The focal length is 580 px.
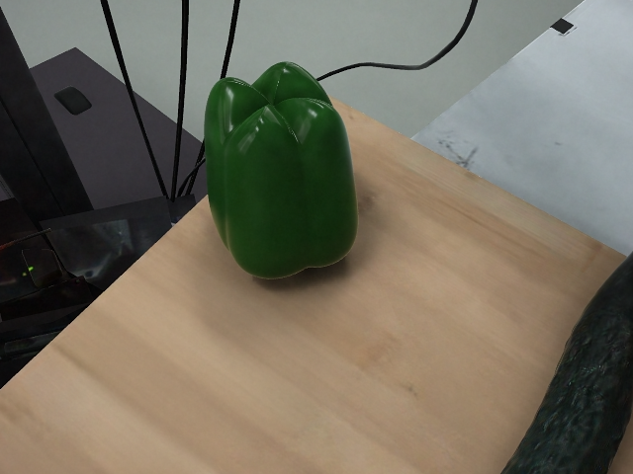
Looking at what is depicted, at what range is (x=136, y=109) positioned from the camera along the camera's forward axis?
0.677m

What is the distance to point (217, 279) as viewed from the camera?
11.24 inches

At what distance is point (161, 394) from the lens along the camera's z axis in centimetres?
25.2

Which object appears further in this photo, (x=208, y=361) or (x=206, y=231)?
(x=206, y=231)

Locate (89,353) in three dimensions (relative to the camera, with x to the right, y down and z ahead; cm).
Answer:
(-10.1, 5.2, 26.0)

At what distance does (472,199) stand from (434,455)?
14.5 centimetres

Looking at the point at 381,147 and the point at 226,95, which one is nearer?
the point at 226,95

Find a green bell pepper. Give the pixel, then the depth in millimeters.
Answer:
(283,154), 231 millimeters

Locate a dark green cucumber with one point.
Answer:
(594,432)

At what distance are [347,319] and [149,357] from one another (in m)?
0.092

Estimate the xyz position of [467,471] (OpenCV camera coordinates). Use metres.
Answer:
(0.064, 0.100, 0.244)

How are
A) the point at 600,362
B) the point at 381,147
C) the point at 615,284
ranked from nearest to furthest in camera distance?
1. the point at 600,362
2. the point at 615,284
3. the point at 381,147

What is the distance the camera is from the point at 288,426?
0.249m

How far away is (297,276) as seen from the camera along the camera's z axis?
0.290m

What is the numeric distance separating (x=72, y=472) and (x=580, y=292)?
25.2cm

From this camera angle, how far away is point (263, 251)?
0.839ft

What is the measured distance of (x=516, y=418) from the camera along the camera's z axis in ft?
0.848

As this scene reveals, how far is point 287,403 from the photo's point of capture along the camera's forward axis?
254 mm

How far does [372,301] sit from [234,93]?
11.9cm
